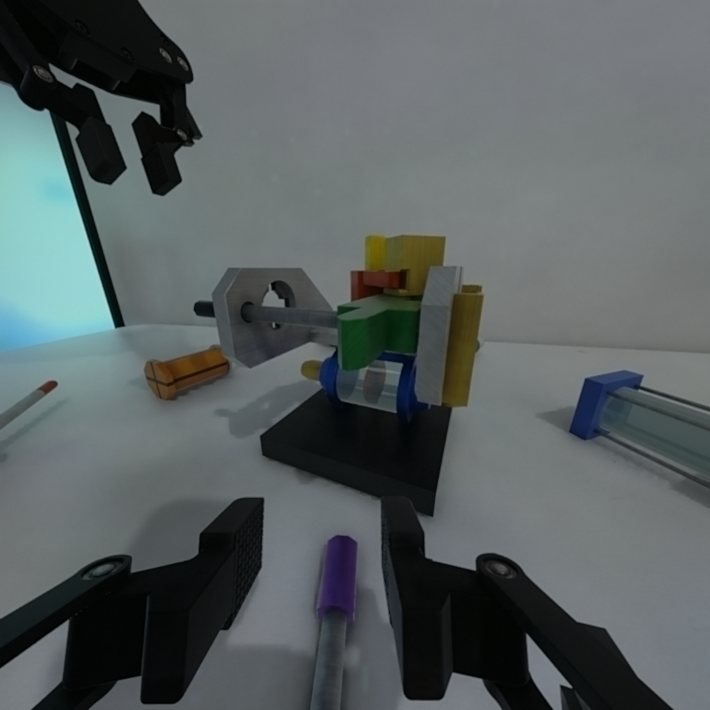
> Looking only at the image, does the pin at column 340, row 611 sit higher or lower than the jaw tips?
lower
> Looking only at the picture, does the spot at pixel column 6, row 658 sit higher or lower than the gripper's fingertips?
lower
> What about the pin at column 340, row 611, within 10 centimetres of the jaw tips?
yes
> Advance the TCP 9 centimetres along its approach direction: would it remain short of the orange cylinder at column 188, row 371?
yes
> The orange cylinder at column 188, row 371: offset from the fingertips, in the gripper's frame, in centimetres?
15.8 left, 5.3 up and 18.7 forward
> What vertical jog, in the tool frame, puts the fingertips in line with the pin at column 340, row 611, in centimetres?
3.7 down
